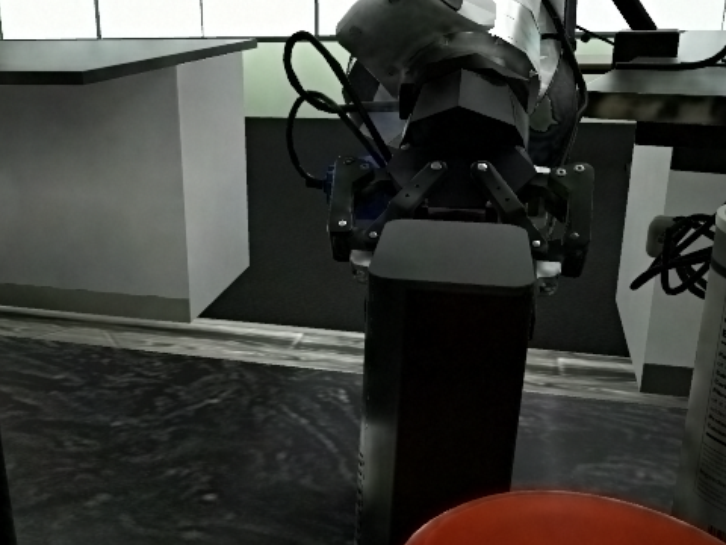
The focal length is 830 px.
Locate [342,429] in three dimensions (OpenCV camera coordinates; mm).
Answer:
(-15, 103, 547)

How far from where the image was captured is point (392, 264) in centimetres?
37.0

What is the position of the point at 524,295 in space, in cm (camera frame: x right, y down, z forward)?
(6.4, 1.0, 35.0)

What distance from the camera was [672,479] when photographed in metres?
0.51

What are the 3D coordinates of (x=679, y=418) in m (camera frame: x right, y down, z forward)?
(0.205, 0.096, 0.577)

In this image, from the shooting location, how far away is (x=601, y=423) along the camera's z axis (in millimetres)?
567

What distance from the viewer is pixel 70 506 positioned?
1.482ft

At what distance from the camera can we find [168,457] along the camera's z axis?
19.87 inches

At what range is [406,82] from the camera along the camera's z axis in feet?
1.75

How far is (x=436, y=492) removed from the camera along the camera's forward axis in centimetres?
38.4

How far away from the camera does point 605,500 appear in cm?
17.5

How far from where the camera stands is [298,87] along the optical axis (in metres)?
0.53
